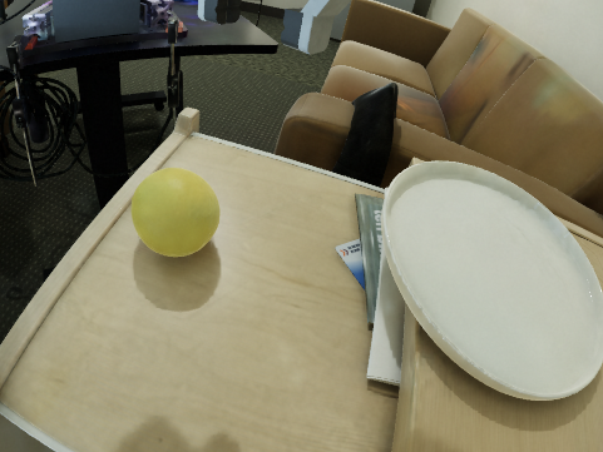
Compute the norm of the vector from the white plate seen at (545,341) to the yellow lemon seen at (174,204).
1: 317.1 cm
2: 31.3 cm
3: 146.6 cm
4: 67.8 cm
2
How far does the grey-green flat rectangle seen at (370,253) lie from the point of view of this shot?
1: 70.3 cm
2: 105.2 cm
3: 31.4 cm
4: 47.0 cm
3
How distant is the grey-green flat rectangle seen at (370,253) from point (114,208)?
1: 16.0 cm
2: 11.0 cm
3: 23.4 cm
3
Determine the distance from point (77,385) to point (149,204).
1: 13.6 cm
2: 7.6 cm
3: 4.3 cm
1
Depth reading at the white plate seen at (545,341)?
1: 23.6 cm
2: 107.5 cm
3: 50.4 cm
1
